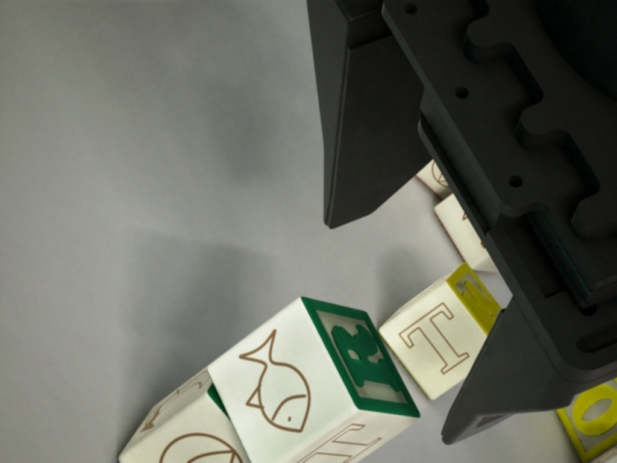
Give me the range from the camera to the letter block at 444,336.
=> roughly 56.6cm
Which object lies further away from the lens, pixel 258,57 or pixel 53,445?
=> pixel 258,57
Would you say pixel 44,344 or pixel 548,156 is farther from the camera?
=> pixel 44,344
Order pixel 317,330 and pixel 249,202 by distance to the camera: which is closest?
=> pixel 317,330
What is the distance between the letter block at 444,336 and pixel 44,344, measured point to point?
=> roughly 18.9cm
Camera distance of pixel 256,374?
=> roughly 38.8cm
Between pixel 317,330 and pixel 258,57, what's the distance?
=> roughly 27.8cm
